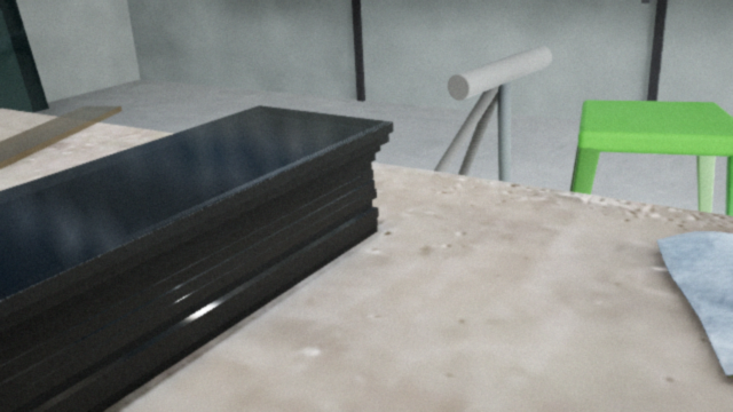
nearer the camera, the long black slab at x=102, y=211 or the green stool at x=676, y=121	long black slab
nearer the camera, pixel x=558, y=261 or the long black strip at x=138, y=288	long black strip at x=138, y=288
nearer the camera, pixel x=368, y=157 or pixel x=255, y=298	pixel x=255, y=298
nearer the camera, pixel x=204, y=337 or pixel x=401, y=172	pixel x=204, y=337
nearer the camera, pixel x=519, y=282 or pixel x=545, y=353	pixel x=545, y=353
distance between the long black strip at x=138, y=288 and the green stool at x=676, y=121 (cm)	165.4
